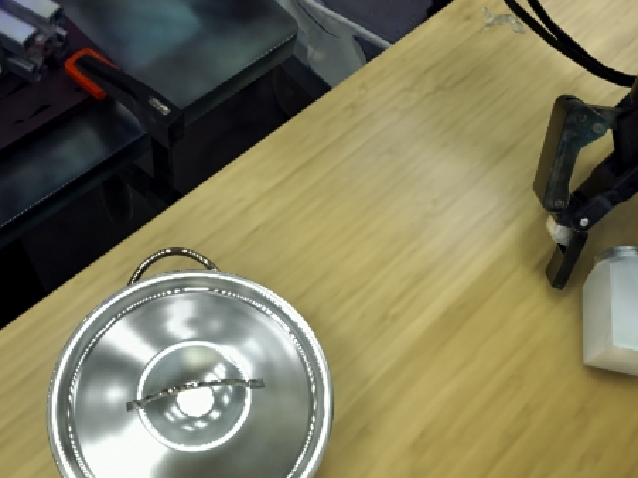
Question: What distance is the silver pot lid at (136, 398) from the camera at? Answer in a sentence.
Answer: The camera is separated from the silver pot lid at (136, 398) by 29.5 cm.

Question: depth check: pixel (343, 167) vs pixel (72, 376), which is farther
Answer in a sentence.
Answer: Between pixel (343, 167) and pixel (72, 376), the one lying at greater depth is pixel (343, 167).

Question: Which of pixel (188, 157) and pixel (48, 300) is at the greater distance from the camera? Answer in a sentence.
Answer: Checking pixel (188, 157) against pixel (48, 300), the farther from the camera turns out to be pixel (188, 157).

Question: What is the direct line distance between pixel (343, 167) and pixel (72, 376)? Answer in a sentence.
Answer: Measured in 3D, the distance from pixel (343, 167) to pixel (72, 376) is 21.0 cm.

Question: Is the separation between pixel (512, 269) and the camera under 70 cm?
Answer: yes

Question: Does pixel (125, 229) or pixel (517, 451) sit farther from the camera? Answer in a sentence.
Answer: Between pixel (517, 451) and pixel (125, 229), the one that lies farther from the camera is pixel (125, 229).

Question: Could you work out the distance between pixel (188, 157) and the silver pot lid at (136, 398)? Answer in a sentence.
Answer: A straight line from pixel (188, 157) to the silver pot lid at (136, 398) would be 114.0 cm long.

